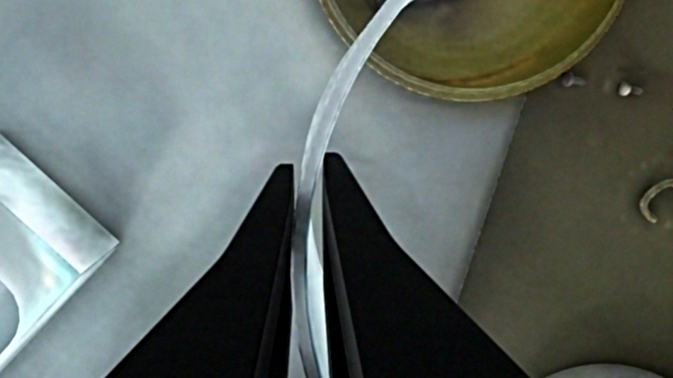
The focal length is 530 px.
Would a move to the left bring the gripper in line with the small curvy wire?
Answer:
no
